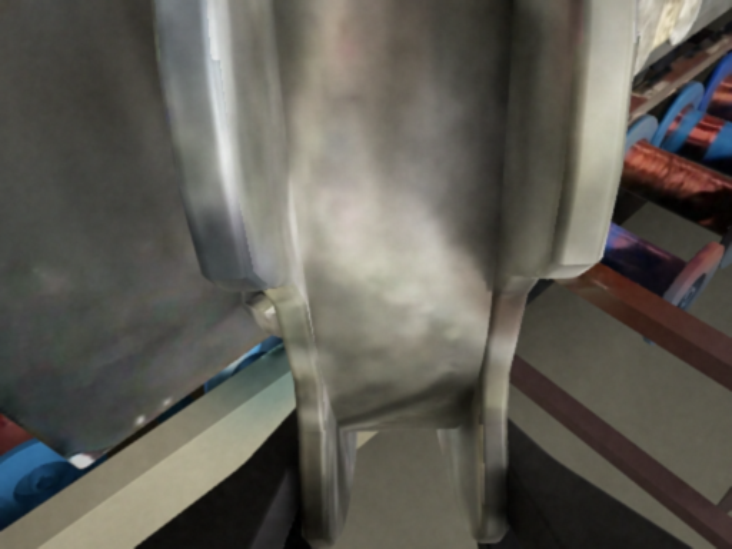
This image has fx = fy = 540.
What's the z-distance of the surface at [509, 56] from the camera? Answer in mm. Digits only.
53
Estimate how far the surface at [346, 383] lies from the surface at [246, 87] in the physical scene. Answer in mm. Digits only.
49
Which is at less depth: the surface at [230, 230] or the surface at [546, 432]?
surface at [230, 230]
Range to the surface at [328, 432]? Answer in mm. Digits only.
81
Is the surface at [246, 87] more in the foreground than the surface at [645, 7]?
yes
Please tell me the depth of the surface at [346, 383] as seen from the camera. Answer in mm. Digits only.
79
